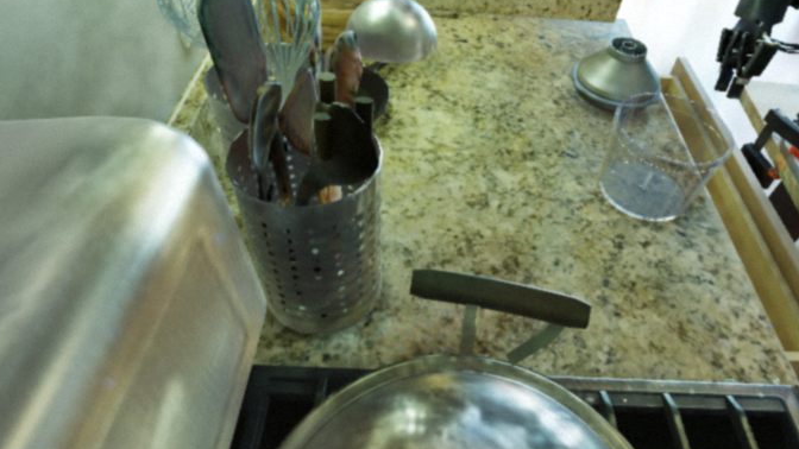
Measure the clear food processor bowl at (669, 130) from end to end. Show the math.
Actual size ≈ 16.1 cm
Opposite edges: (644, 219), (685, 98)
Size in the image = √((685 − 644)² + (219 − 98)²) = 128 px
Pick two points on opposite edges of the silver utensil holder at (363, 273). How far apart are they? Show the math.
Actual size ≈ 11.3 cm
Opposite edges: (246, 230), (381, 231)
Size in the image = √((381 − 246)² + (231 − 230)²) = 135 px
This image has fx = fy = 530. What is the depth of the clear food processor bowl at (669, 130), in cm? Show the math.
Depth = focal length × actual size / size in the image = 530 × 16.1 / 128 = 66.7 cm
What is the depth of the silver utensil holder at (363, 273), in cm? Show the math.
Depth = focal length × actual size / size in the image = 530 × 11.3 / 135 = 44.4 cm
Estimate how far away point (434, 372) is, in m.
0.395
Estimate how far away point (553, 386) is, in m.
0.394
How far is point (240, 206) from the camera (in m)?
0.416
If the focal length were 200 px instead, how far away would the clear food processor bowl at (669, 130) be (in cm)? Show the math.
Depth = focal length × actual size / size in the image = 200 × 16.1 / 128 = 25.2 cm
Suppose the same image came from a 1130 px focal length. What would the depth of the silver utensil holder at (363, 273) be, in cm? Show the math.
Depth = focal length × actual size / size in the image = 1130 × 11.3 / 135 = 94.6 cm
